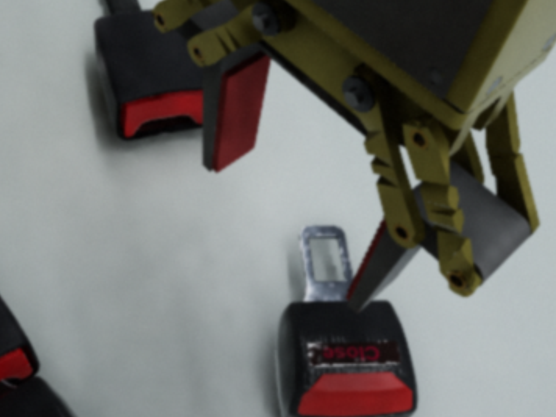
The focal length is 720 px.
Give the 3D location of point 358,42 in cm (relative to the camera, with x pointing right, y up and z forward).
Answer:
(1.9, 4.0, 17.0)

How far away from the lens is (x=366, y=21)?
164 millimetres

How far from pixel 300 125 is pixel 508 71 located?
0.227 meters

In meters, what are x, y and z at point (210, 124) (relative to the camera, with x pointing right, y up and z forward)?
(-0.025, 0.031, 0.265)

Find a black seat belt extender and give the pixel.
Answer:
[364, 359]

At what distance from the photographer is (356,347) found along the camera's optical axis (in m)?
0.283

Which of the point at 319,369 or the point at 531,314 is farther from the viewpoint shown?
the point at 531,314

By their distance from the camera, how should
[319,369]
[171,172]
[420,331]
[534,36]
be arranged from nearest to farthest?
1. [534,36]
2. [319,369]
3. [420,331]
4. [171,172]

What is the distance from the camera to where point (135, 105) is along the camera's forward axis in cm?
33.6

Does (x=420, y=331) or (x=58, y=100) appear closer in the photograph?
(x=420, y=331)

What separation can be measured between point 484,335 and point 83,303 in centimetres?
17.7

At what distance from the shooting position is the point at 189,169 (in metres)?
0.355

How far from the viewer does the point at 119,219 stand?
333 millimetres

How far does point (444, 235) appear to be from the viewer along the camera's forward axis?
197mm

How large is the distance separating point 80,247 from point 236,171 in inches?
3.38

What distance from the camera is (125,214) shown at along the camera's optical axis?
335 mm

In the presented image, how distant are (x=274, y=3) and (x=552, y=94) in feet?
0.934

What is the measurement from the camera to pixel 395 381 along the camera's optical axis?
279mm
